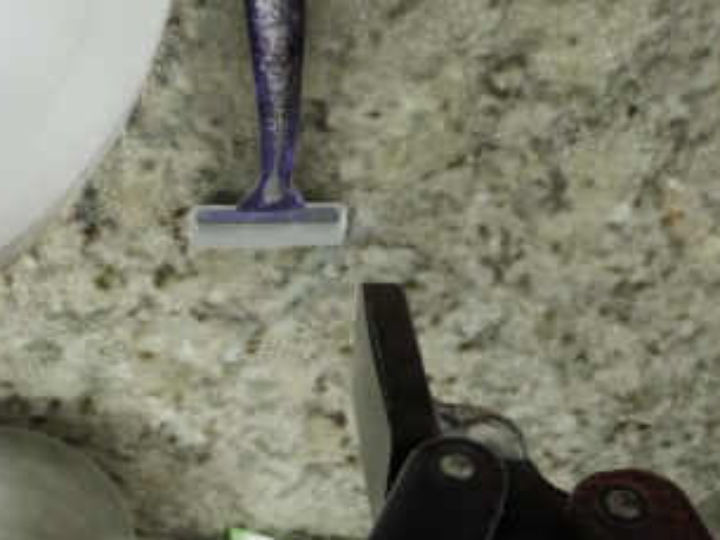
Q1. Is point (468, 446) further back in the scene than point (638, 83)? Write 1 for yes and 0 for no.
A1. 0

Q2. Give the depth of point (164, 36) relative to the camera. Tell me briefly.
A2. About 27.4 cm from the camera.

Q3. delta depth point (355, 491) vs point (194, 173)? Tell me briefly.
A3. 7.7 cm.

Q4. Please tell me the depth of point (17, 432) as seen from the camera. Tell me briefly.
A4. About 32.1 cm.

